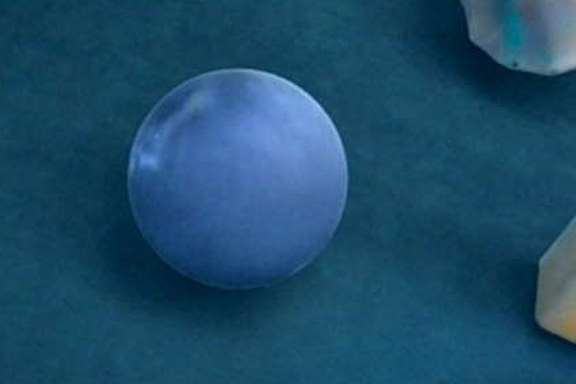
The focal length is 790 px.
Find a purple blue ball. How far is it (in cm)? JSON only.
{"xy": [221, 155], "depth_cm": 19.6}
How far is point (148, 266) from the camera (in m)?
0.237
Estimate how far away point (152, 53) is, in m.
0.309
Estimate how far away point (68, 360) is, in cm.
20.9
